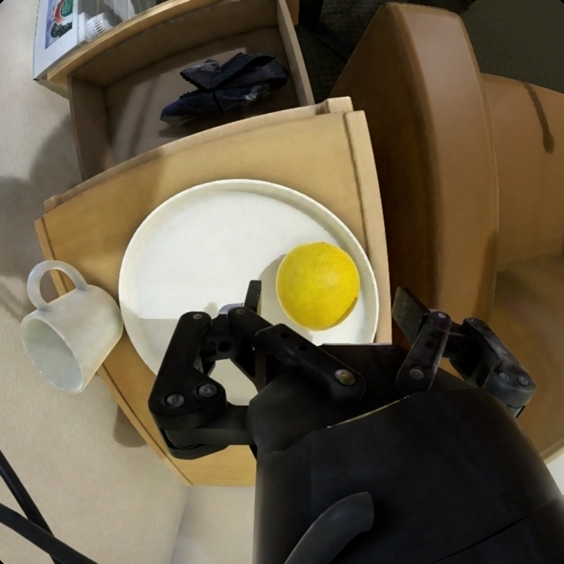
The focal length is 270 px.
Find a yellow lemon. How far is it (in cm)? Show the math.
Position in the image: (316, 294)
Endpoints: (317, 241), (317, 331)
Span in pixels = 331 - 241 = 90 px
Physical span: about 6.8 cm
Depth = focal length * physical span / span in pixels = 270 * 6.8 / 90 = 20.4 cm
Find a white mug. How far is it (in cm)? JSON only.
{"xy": [73, 340], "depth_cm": 18.6}
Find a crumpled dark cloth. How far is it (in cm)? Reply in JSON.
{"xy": [261, 75], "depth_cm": 27.1}
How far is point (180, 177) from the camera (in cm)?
22.7
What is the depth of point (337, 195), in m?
0.23
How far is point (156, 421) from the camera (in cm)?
6.6
